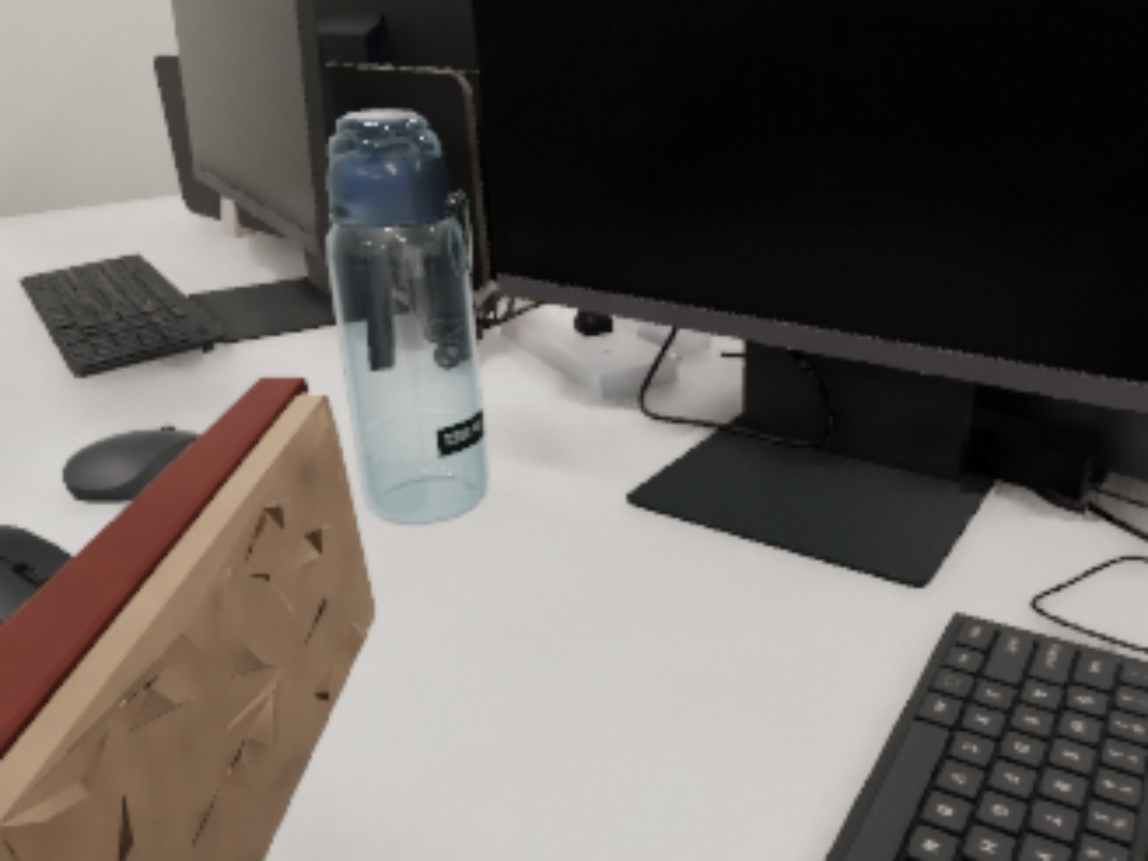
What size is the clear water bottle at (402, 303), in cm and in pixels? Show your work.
True span ≈ 26.2 cm
Edge pixels: (388, 109), (420, 524)
Span in the image = √((420 - 388)² + (524 - 109)²) = 416 px
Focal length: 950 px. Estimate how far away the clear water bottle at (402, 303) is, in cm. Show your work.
Depth = focal length × true span / span in the image = 950 × 26.2 / 416 = 59.8 cm
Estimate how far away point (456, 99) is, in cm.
102.4
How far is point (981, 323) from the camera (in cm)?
56.7
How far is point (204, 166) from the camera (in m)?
1.18
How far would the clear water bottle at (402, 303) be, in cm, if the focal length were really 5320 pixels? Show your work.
Depth = focal length × true span / span in the image = 5320 × 26.2 / 416 = 335.1 cm
